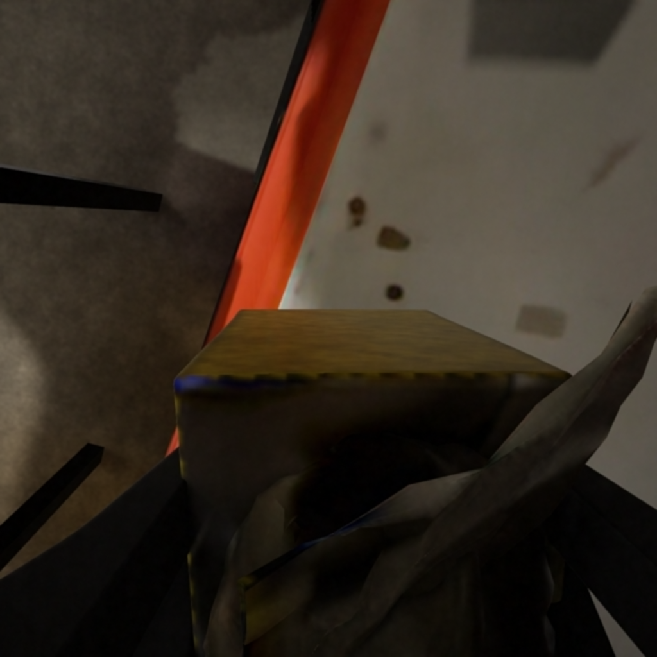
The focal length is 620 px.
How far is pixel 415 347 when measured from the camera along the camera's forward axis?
0.089 metres

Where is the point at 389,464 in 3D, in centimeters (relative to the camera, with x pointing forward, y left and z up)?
(6.6, -0.7, -1.5)

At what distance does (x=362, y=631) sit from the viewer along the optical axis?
57 mm

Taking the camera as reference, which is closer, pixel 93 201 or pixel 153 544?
pixel 153 544

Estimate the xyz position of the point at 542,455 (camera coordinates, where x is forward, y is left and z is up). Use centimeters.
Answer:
(5.2, -1.8, -1.1)

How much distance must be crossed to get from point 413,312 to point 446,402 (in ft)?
0.229

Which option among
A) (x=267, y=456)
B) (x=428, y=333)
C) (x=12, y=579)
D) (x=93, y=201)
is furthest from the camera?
(x=93, y=201)

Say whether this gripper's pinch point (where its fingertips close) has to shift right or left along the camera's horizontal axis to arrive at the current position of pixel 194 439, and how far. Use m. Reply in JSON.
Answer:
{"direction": "left", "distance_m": 0.021}

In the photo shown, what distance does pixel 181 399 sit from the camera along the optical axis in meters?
0.070

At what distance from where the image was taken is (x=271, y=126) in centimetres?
61.2

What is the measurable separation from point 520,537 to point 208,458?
0.035 m

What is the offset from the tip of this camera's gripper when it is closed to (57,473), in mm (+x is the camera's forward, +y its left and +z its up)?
(706, 358, -168)

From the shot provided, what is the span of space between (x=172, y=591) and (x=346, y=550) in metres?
0.043

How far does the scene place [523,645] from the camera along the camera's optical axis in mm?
63

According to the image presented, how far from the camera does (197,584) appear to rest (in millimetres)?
75

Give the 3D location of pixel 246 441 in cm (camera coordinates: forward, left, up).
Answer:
(7.1, 1.0, -1.3)

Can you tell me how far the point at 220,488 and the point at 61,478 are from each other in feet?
2.660

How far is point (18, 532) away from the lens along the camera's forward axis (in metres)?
0.660

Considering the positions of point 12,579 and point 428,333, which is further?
point 428,333

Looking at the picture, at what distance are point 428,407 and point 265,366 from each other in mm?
20

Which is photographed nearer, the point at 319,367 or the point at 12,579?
the point at 12,579

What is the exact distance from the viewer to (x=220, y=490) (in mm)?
72

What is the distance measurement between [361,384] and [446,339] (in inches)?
1.24

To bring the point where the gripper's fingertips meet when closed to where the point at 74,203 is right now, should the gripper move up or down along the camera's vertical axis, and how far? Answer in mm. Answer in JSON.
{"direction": "up", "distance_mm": 134}

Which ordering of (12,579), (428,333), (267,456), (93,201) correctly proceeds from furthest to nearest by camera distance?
1. (93,201)
2. (428,333)
3. (267,456)
4. (12,579)

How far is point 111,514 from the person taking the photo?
0.063m

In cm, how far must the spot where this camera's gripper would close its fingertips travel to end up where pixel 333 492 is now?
3.2
